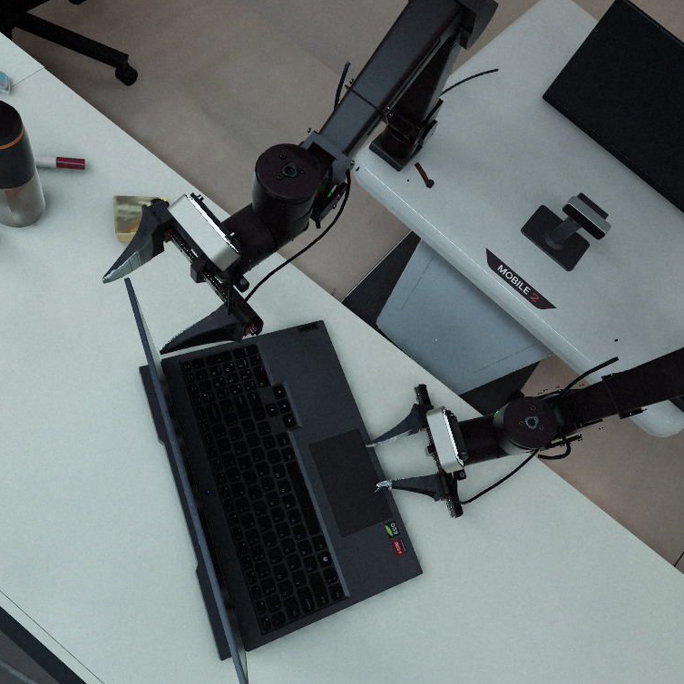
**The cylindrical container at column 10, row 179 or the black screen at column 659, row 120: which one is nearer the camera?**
the cylindrical container

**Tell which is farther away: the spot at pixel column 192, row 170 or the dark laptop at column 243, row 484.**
the spot at pixel column 192, row 170

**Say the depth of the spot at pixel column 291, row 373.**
82.7 cm

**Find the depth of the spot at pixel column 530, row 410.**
74.0 cm

